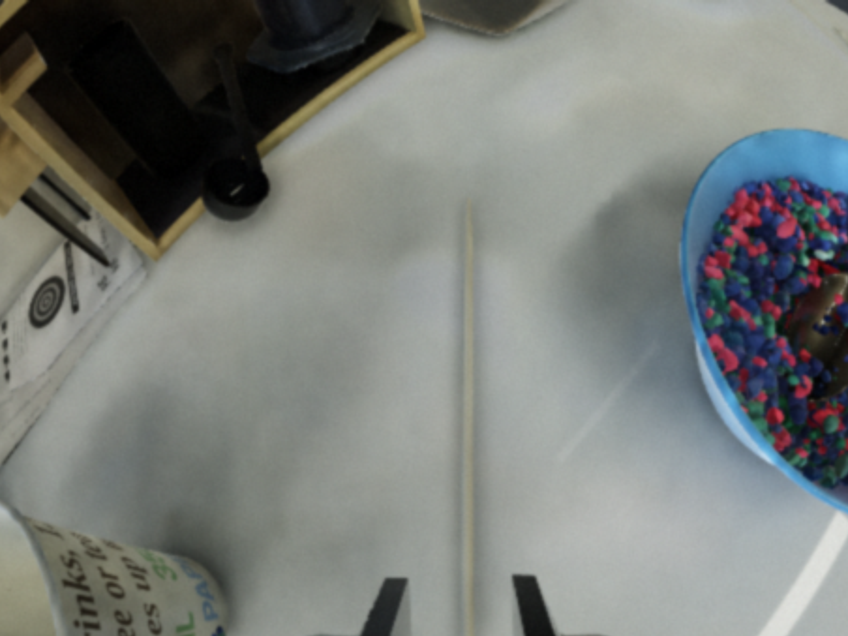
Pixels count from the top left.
**Question:** How should I move — left/right, up/down — so the gripper aims at the black coffee scoop at (250,188)?
**Answer:** 13.6 centimetres left / 17.5 centimetres up

**Question:** What's the horizontal offset of the leaflet at (15,423) from the tool tip in this view?
**Answer:** 32.4 centimetres left

**Question:** please estimate depth for the blue bowl at (809,158)
**Answer:** 18.2 centimetres

**Question:** How far does the TCP still need to travel forward to reach the level of the leaflet at (15,423)?
**Answer:** 12.6 centimetres

**Question:** Identify the one nearer the gripper fingertips: the spot at (528,254) or the spot at (408,53).
**Answer:** The spot at (528,254)

**Question:** Say whether I should move up or down, in my camera's view, to point at the blue bowl at (809,158).
**Answer:** Up

**Question:** Depth reading at the black coffee scoop at (250,188)?
**Answer:** 26.8 centimetres

